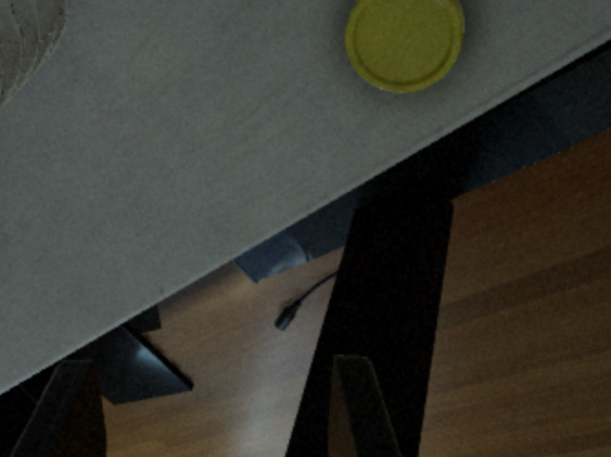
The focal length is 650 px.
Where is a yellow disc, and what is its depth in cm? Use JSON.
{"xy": [399, 42], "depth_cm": 18.1}
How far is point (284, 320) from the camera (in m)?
1.292
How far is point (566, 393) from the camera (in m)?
1.258
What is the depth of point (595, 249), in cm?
98.8
